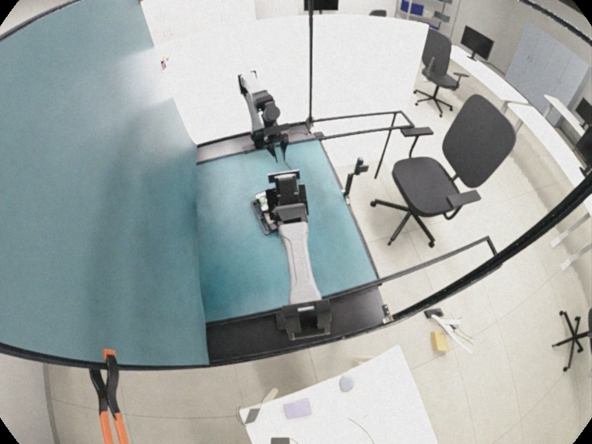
(1) Quick one: depth of the point at [391, 338]?
Solution: 1.44 m.
(2) Which lies at a shorter distance from the camera: the point at [468, 222] or the box at pixel [305, 410]?
Solution: The box at pixel [305, 410].
(3) In this picture, how far from the camera is the point at [92, 233]?
Solution: 0.38 m.
(4) the depth at the point at [191, 383]?
Solution: 1.31 m.
(5) What's the distance to the point at [475, 292] from the camera position?
Solution: 1.54 m.
(6) How far away from the viewer does the point at [310, 176] sit?
Solution: 1.20 m.
